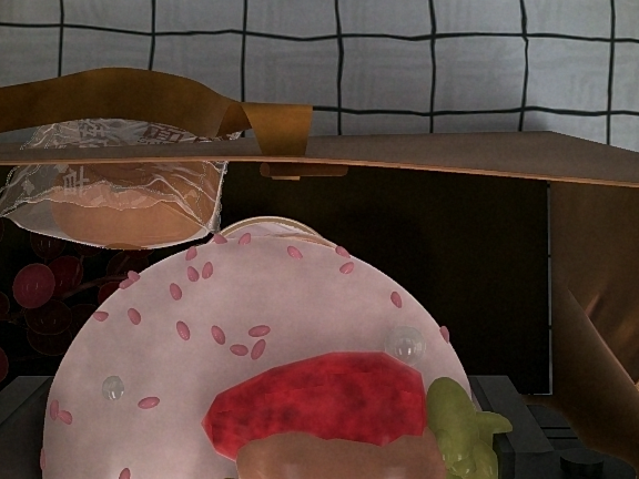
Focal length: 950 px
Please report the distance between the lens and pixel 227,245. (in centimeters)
14.3 centimeters from the camera.
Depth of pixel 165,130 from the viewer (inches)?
The camera is 18.8 inches from pixel 165,130.
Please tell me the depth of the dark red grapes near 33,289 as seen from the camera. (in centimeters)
About 46.1 centimeters.
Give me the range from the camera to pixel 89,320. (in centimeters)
14.4 centimeters, roughly.
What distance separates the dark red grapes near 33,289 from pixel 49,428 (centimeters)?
33.5 centimeters
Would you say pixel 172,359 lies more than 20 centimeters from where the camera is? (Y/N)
N
